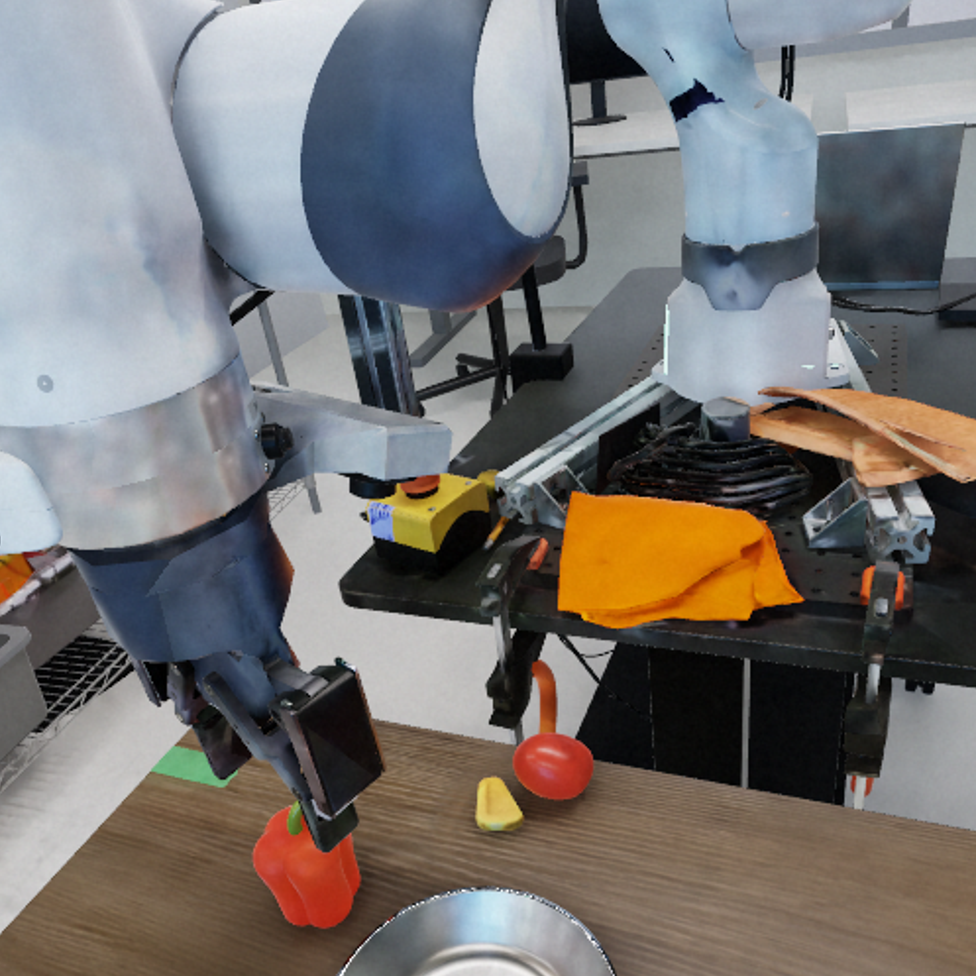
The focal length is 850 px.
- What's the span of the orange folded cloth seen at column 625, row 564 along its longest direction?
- I'd guess 16.5 cm.
